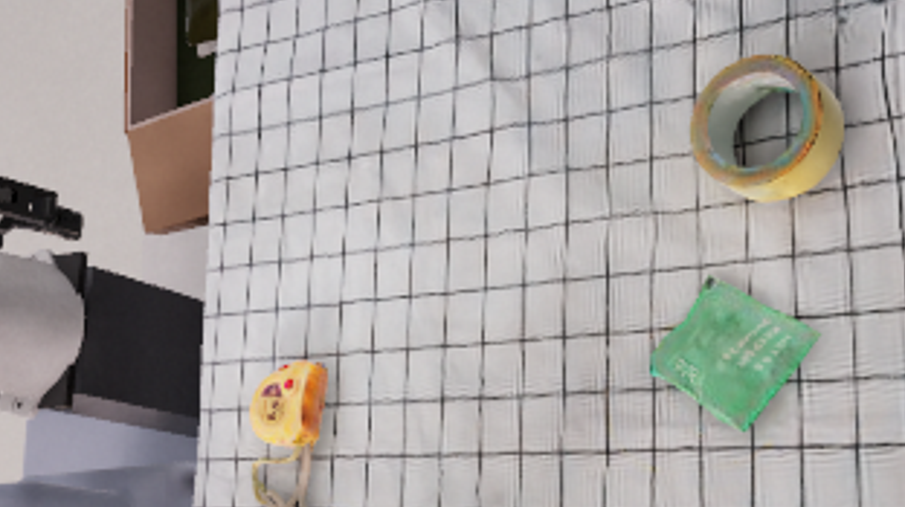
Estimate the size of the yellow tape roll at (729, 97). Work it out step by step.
Physical span ≈ 10.9 cm
Opposite edges: (707, 84), (826, 172)
Apparent span = √((826 - 707)² + (172 - 84)²) = 148 px
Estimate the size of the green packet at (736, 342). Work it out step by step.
Physical span ≈ 8.8 cm
Opposite edges: (696, 402), (763, 304)
Apparent span = √((763 - 696)² + (402 - 304)²) = 119 px
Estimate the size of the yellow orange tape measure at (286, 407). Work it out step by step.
Physical span ≈ 7.5 cm
Opposite edges: (281, 445), (293, 362)
Apparent span = √((293 - 281)² + (445 - 362)²) = 84 px
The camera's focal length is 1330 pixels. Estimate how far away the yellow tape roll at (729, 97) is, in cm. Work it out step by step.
Depth = focal length · physical span / apparent span = 1330 · 10.9 / 148 = 98.0 cm
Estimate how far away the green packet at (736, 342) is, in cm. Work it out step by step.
Depth = focal length · physical span / apparent span = 1330 · 8.8 / 119 = 98.4 cm
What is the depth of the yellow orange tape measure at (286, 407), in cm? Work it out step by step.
Depth = focal length · physical span / apparent span = 1330 · 7.5 / 84 = 118.8 cm
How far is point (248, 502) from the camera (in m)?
1.24
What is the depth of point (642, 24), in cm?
110.8
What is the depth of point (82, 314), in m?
1.43
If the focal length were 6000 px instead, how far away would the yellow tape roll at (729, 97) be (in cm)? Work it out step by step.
Depth = focal length · physical span / apparent span = 6000 · 10.9 / 148 = 441.9 cm
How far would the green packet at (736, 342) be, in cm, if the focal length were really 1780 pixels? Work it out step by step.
Depth = focal length · physical span / apparent span = 1780 · 8.8 / 119 = 131.6 cm
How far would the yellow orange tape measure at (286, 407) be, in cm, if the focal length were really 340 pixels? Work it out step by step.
Depth = focal length · physical span / apparent span = 340 · 7.5 / 84 = 30.4 cm
